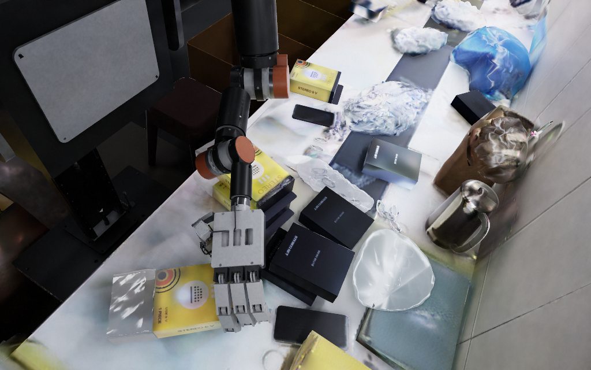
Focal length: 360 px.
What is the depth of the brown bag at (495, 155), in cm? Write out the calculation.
Real span ~ 18.8 cm
Edges: (466, 133), (521, 174)
Span in the image = sqrt((521 - 466)**2 + (174 - 133)**2) = 69 px
Depth = focal length * real span / span in the image = 360 * 18.8 / 69 = 98.1 cm
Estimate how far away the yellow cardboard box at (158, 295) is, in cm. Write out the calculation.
Real span ~ 14.4 cm
Edges: (155, 268), (164, 337)
Span in the image = sqrt((164 - 155)**2 + (337 - 268)**2) = 70 px
Depth = focal length * real span / span in the image = 360 * 14.4 / 70 = 74.1 cm
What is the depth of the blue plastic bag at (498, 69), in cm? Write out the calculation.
Real span ~ 33.4 cm
Edges: (465, 36), (519, 90)
Span in the image = sqrt((519 - 465)**2 + (90 - 36)**2) = 76 px
Depth = focal length * real span / span in the image = 360 * 33.4 / 76 = 158.2 cm
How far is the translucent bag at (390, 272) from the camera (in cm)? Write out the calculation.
Real span ~ 20.0 cm
Edges: (356, 258), (430, 290)
Span in the image = sqrt((430 - 356)**2 + (290 - 258)**2) = 81 px
Depth = focal length * real span / span in the image = 360 * 20.0 / 81 = 88.9 cm
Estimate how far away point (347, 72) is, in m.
1.474
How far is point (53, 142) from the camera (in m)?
0.574
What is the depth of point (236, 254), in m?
0.695
